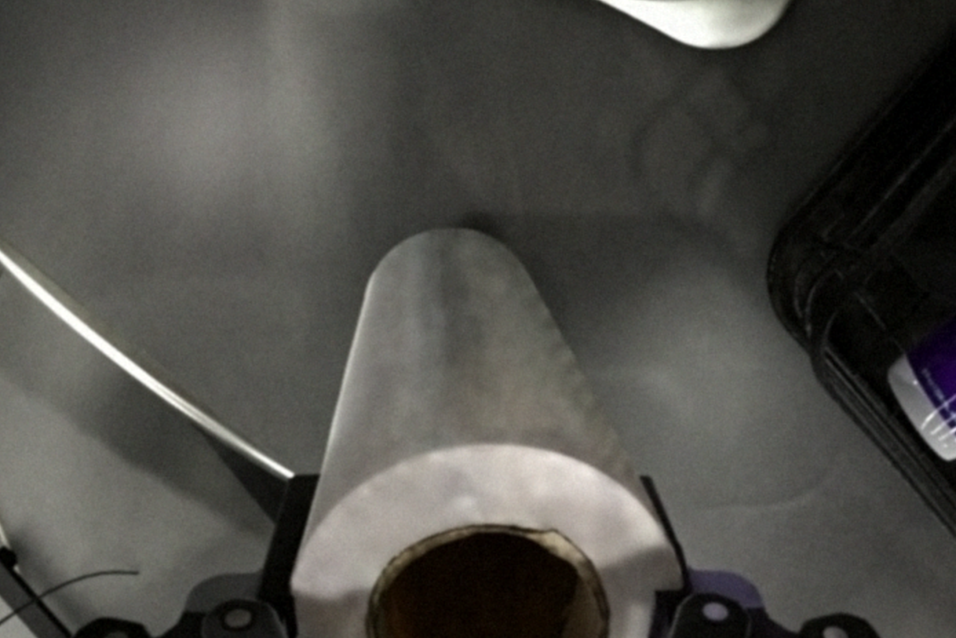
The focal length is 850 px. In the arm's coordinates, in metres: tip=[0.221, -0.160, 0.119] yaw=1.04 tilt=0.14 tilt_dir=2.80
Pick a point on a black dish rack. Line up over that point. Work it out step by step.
Black dish rack: pixel (856, 276)
Spot straight below the gripper: (472, 281)
Gap right in the picture: about 0.117 m
Gap up in the picture: about 0.032 m
Picture right, in the arm's axes = (cos(yaw), sin(yaw)) = (cos(1.04), sin(1.04)) = (0.506, 0.862)
Picture up, in the arm's axes = (-sin(yaw), cos(yaw)) = (-0.862, 0.506)
Move = gap right * picture right + gap up * picture up = 0.117 * (0.506, 0.862) + 0.032 * (-0.862, 0.506) = (0.032, 0.117) m
Target = tip + move = (0.221, -0.160) + (0.032, 0.117) = (0.253, -0.043) m
Length of the move = sqrt(0.032^2 + 0.117^2) = 0.121 m
Lined up to begin with (within 0.02 m)? 0.121 >= 0.02, so no
